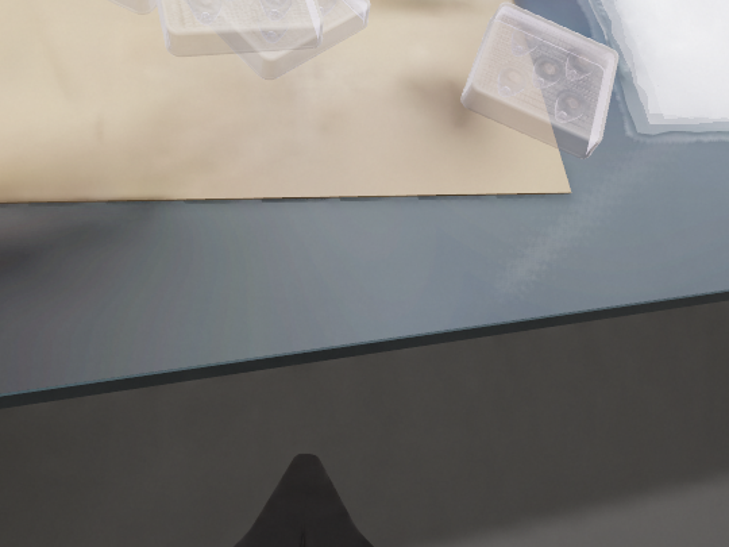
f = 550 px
What's the spatial distance between the clear plastic tray @ 226,10 and the tan cardboard sheet @ 66,119?
[1] 6.1 centimetres [2] 12.0 centimetres
2
I want to know how far pixel 96,155 is from pixel 47,173.
[1] 1.4 centimetres [2] 2.9 centimetres [3] 0.7 centimetres
2
Pixel 47,173 — depth?
[1] 52.6 centimetres [2] 31.2 centimetres
2
What distance separates pixel 49,122 from pixel 347,141?
[1] 8.2 centimetres [2] 12.3 centimetres [3] 18.5 centimetres
3
Estimate the camera's range to the tan cardboard sheet @ 66,119.
[1] 33.0 centimetres [2] 19.7 centimetres
1
Estimate the camera's range to pixel 281,164.
[1] 35.2 centimetres [2] 61.4 centimetres
1
